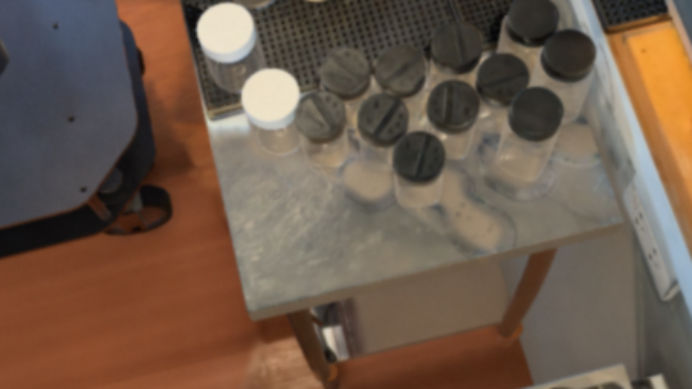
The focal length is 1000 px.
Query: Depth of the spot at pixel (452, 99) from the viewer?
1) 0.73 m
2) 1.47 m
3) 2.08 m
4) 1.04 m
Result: 4) 1.04 m
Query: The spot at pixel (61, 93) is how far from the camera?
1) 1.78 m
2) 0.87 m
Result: 1) 1.78 m
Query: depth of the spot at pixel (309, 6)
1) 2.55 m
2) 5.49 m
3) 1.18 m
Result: 3) 1.18 m
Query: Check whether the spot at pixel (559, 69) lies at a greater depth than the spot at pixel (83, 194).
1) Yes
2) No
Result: 2) No
